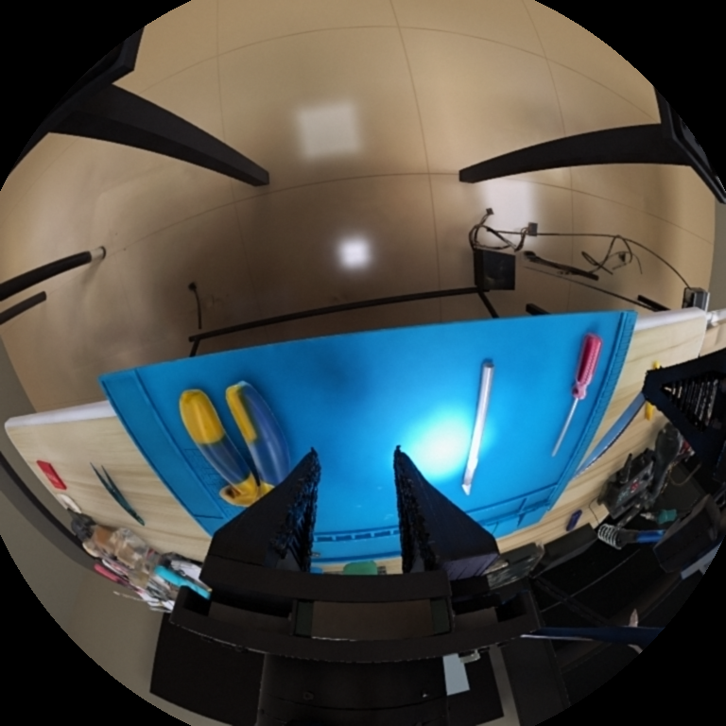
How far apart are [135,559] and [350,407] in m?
0.474

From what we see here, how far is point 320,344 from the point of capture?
0.151 m

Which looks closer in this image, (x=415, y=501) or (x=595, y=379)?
(x=415, y=501)

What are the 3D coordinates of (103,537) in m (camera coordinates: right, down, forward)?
(-0.452, 0.304, 0.258)

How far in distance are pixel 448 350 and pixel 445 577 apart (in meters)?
0.125

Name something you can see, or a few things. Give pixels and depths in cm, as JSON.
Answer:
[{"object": "yellow blue pliers", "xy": [268, 436], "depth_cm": 15.8}, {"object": "red handle screwdriver", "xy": [583, 380], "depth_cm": 16.6}, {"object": "power supply", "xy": [501, 273], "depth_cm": 78.5}]

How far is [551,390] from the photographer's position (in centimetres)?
18.3

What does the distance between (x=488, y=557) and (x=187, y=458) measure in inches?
8.82

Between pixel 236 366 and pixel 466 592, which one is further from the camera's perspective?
pixel 236 366

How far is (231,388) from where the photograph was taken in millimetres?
148

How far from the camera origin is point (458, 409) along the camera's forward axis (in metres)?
0.181

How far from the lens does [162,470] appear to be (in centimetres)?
19.7

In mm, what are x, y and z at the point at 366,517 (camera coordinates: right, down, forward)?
(3, 149, 239)

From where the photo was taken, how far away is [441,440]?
0.194 metres

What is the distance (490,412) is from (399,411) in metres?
0.070

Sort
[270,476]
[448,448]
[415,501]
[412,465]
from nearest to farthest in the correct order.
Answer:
1. [415,501]
2. [412,465]
3. [270,476]
4. [448,448]

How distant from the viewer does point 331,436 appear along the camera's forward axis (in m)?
0.184

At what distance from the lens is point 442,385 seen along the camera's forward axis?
17.0 centimetres
